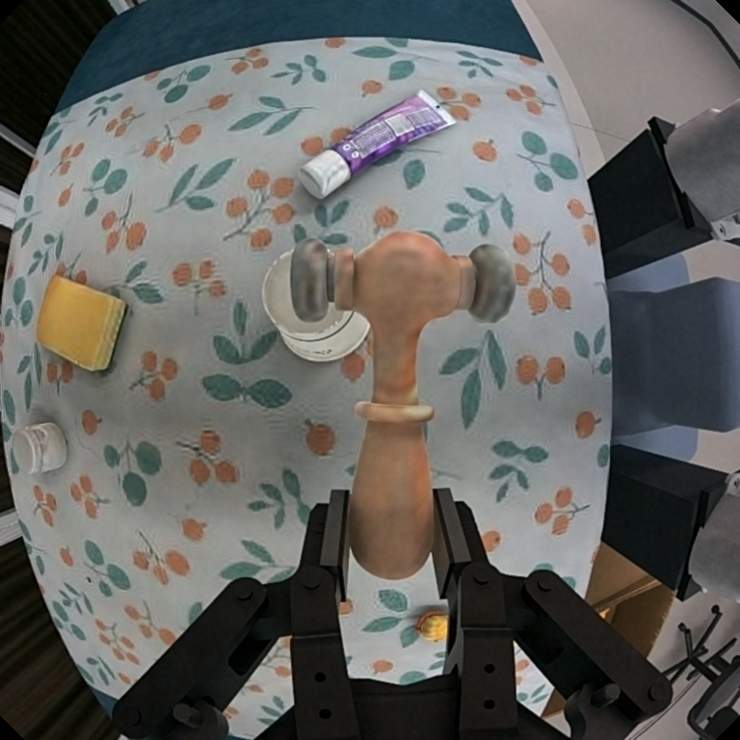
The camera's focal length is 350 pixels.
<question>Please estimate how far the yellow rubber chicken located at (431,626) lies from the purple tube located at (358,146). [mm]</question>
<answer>416</answer>
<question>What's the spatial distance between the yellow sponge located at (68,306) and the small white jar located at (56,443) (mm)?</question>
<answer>142</answer>
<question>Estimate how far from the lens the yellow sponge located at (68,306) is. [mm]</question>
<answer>241</answer>
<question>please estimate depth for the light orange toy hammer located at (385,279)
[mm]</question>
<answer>105</answer>
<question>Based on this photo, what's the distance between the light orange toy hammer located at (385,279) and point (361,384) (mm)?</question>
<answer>174</answer>
